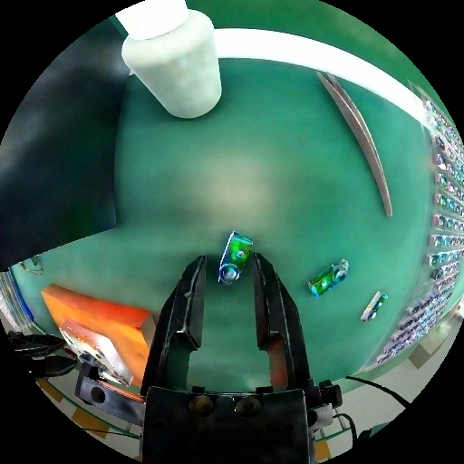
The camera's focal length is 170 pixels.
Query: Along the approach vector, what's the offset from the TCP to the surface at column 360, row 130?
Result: 27 millimeters
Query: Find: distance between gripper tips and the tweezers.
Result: 125 millimeters
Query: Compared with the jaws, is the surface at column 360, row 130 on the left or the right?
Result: right
